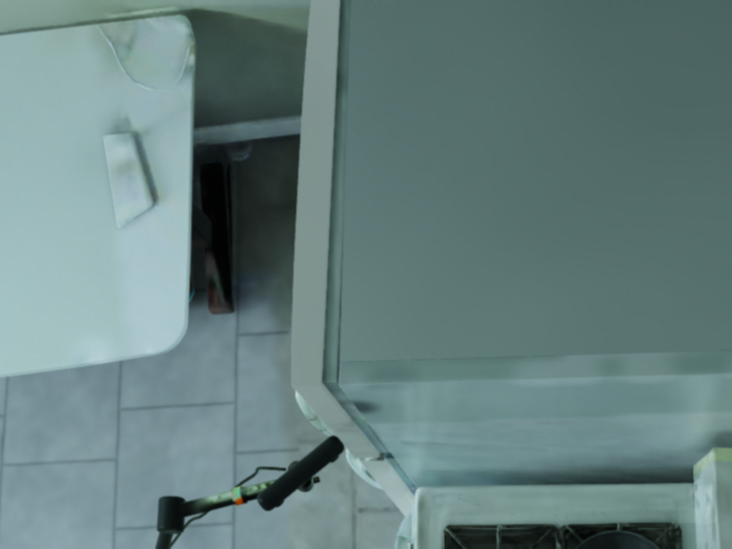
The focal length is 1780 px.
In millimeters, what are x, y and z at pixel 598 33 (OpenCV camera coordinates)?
(380, -394, 2904)

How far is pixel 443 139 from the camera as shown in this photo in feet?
9.494

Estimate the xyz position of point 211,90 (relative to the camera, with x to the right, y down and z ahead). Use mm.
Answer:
(-385, -459, 4417)

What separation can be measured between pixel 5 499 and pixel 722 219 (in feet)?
7.731

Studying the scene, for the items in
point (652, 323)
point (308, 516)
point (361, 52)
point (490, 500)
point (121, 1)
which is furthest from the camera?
point (308, 516)

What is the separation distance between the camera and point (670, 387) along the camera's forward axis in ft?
9.039

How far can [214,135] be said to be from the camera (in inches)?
182.91

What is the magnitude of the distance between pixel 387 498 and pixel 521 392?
1.550m

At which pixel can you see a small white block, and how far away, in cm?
(119,159), 388.2 cm

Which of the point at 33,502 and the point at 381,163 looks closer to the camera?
the point at 381,163

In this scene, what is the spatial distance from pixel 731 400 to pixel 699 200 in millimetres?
325

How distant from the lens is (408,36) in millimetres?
2967

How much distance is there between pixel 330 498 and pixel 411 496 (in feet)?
2.564

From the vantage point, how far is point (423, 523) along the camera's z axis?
10.917ft

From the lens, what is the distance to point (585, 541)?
3182mm

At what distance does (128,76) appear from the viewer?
3.955 m

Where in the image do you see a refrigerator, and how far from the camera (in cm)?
(330, 134), 293.4 cm

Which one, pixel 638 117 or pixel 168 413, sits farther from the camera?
pixel 168 413

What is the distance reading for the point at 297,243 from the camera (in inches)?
113.44

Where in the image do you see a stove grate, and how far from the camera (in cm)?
[498, 526], 327.5 cm
